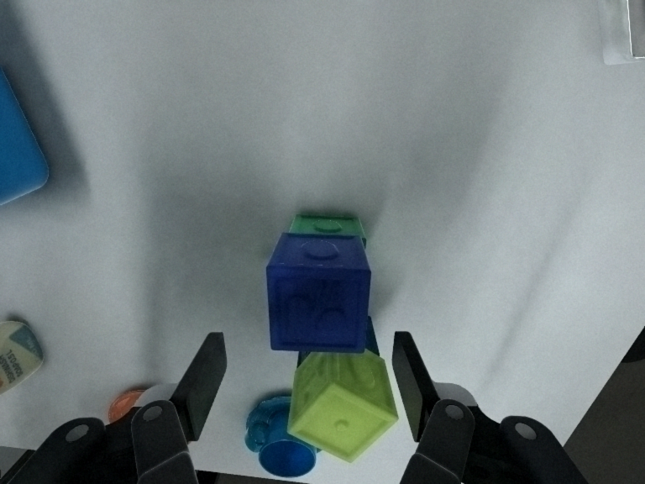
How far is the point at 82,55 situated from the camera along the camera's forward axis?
0.682 feet

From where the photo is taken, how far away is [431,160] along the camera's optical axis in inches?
9.06

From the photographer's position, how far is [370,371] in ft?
0.69

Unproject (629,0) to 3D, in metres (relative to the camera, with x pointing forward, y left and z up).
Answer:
(0.175, -0.183, 0.144)

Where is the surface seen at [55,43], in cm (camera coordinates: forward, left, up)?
(20.5, 18.7, 13.9)

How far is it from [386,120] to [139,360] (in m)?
0.34

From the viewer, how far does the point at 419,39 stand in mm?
201

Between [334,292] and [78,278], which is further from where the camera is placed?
[78,278]

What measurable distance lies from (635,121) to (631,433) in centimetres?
176.0

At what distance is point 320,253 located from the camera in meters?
0.17

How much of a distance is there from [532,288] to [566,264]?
0.04 meters

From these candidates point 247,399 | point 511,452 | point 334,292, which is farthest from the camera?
point 247,399

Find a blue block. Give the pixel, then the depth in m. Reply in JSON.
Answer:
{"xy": [322, 301], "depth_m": 0.156}

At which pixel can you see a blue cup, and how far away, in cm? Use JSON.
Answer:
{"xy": [285, 449], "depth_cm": 32.8}

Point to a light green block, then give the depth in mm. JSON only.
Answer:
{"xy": [359, 386], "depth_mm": 193}

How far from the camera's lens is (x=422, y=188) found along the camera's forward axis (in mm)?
238

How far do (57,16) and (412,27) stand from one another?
242 millimetres

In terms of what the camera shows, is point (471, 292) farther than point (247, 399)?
No

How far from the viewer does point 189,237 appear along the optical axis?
257mm

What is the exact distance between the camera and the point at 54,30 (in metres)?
0.20
